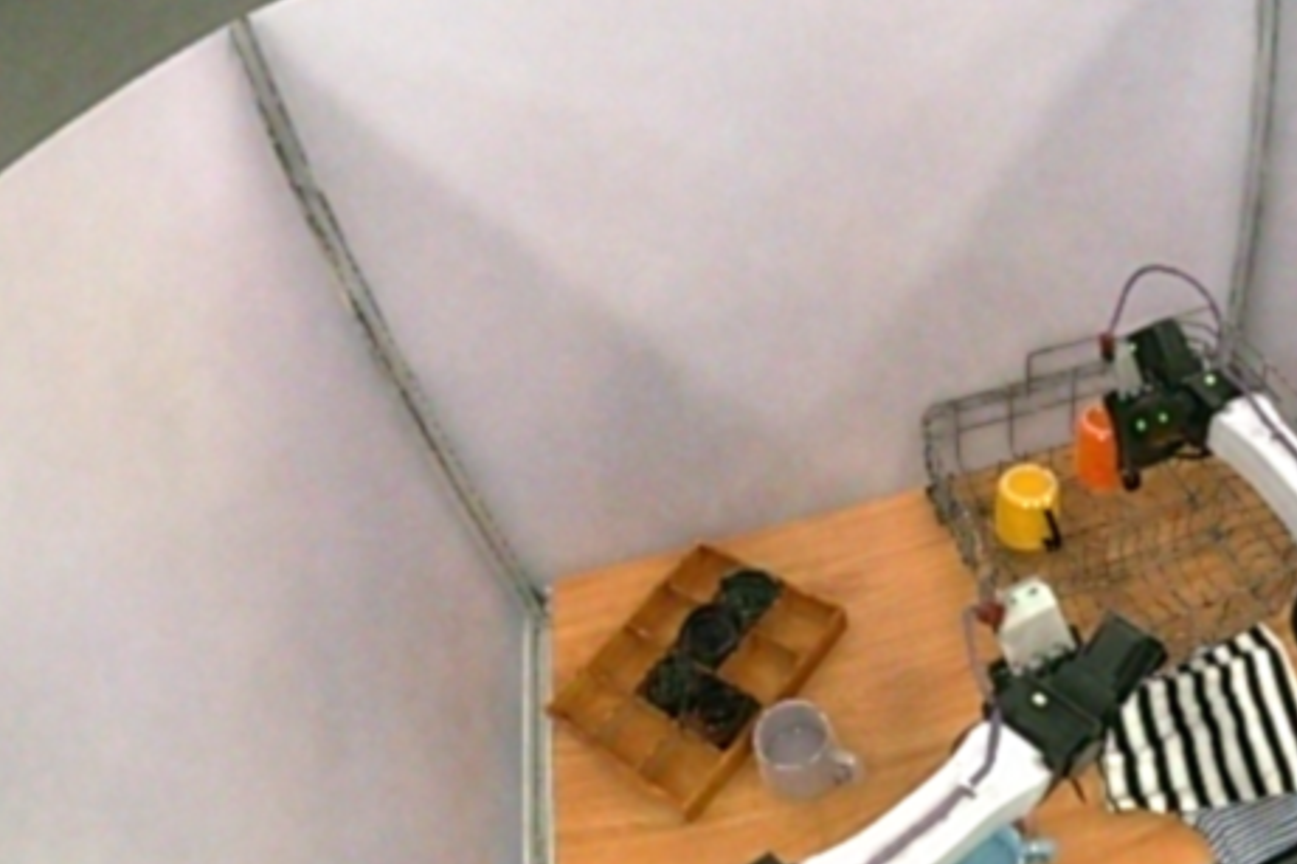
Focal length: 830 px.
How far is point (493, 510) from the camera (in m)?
1.19
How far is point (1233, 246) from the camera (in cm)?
108.6
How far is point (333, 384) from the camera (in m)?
0.84
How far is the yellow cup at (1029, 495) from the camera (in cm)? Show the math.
Real size ≈ 11.4 cm
Edges: (1029, 464), (1029, 548)
Apparent size = 548 - 464 = 84 px
Distance = focal length × real size / apparent size = 830 × 11.4 / 84 = 112.6 cm
